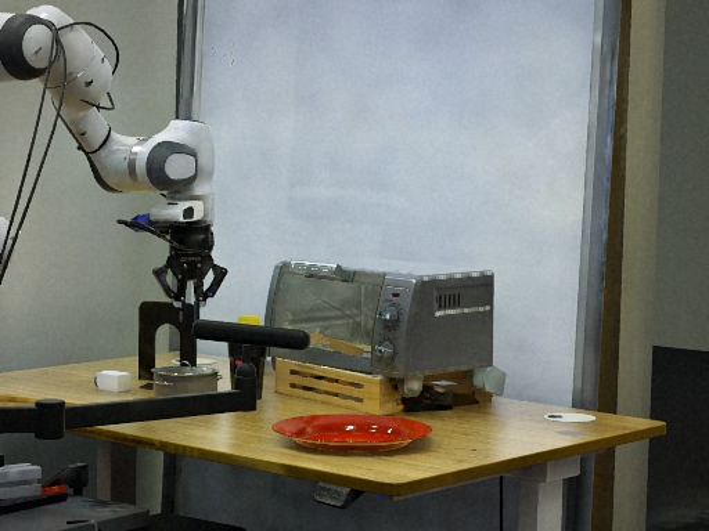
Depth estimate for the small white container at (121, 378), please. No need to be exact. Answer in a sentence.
From the lens, the small white container at (121, 378) is about 350cm away.
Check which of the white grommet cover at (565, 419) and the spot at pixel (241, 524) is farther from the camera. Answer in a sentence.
Checking the white grommet cover at (565, 419) against the spot at pixel (241, 524), the farther from the camera turns out to be the spot at pixel (241, 524).
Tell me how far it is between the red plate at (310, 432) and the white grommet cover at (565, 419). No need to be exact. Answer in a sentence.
The red plate at (310, 432) and the white grommet cover at (565, 419) are 48cm apart.
